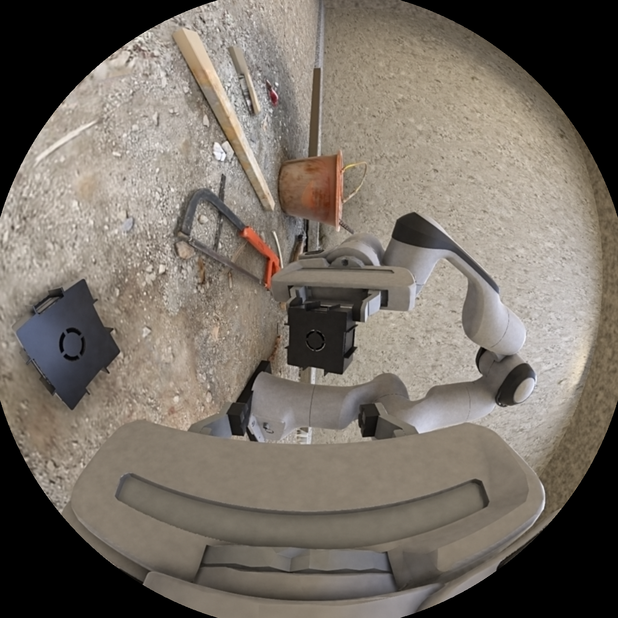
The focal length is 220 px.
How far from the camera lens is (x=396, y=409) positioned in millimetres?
415

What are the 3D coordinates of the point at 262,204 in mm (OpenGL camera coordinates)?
(-117, 265, -512)

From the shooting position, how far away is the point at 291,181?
588 mm

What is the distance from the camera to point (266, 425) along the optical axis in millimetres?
472

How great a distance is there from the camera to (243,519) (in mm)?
48

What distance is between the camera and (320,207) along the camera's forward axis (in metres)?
0.61

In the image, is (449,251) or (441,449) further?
(449,251)

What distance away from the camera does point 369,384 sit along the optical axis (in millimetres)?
511

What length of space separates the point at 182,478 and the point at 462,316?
527 millimetres

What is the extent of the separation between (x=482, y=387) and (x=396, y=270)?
0.41 m

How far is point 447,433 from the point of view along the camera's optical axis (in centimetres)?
8.2

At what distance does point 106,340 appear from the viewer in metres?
0.11

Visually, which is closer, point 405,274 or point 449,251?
point 405,274

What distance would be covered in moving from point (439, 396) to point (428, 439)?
1.463 ft

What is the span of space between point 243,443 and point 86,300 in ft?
0.46

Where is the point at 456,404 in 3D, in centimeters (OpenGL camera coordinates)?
(34.0, -22.2, -40.3)

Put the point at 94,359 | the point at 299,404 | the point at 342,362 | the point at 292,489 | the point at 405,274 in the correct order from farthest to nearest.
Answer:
the point at 299,404 → the point at 405,274 → the point at 342,362 → the point at 94,359 → the point at 292,489

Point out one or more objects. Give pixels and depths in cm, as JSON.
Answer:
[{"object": "orange bucket", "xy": [308, 188], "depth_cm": 58.2}, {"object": "orange handled hacksaw", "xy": [269, 254], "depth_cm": 55.4}, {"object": "board", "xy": [240, 68], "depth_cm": 23.9}, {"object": "black plastic electrical box", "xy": [343, 336], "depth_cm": 21.3}]
